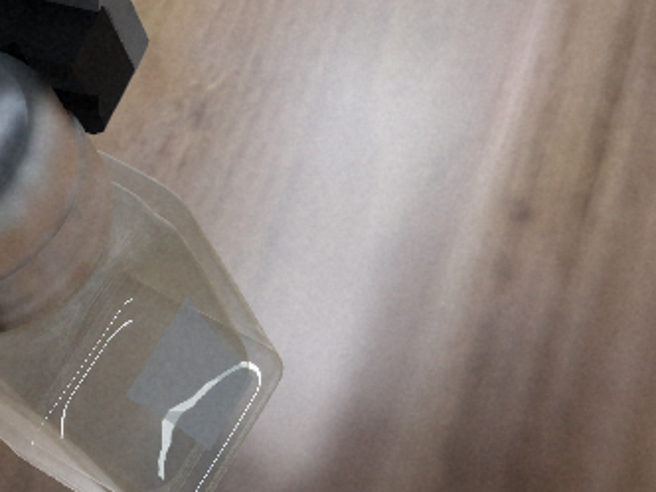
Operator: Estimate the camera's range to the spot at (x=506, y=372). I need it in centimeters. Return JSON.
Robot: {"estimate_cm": 24.4}
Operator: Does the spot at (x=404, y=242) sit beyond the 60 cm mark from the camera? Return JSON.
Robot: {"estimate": false}
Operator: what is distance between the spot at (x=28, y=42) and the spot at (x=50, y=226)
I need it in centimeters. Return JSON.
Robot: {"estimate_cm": 2.4}
